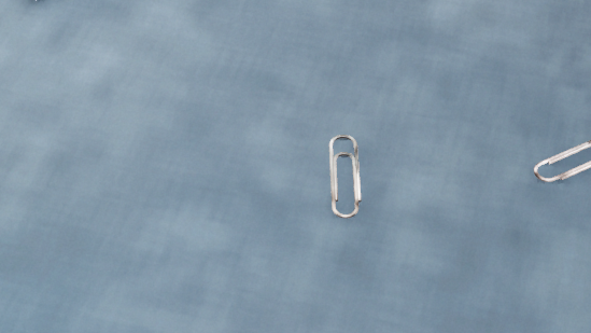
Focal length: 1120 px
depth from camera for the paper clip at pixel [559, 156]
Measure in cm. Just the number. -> 29.8
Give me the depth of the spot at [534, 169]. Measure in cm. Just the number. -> 29.6
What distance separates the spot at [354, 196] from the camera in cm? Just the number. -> 29.0
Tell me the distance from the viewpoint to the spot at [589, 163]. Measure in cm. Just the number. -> 29.7
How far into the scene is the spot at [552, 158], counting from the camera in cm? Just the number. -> 29.8
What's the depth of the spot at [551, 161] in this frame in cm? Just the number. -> 29.7
